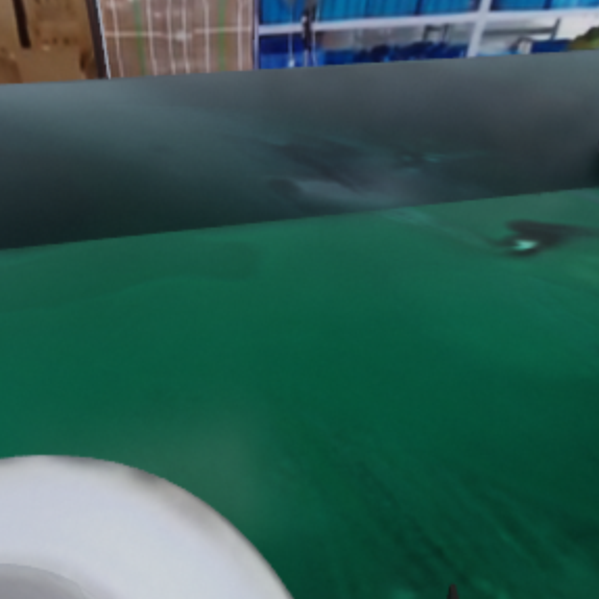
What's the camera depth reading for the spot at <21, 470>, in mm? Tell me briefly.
Looks like 48 millimetres.
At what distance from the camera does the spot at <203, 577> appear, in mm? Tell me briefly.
Roughly 42 millimetres from the viewpoint.
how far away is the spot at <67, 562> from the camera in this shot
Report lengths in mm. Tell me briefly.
41 millimetres.
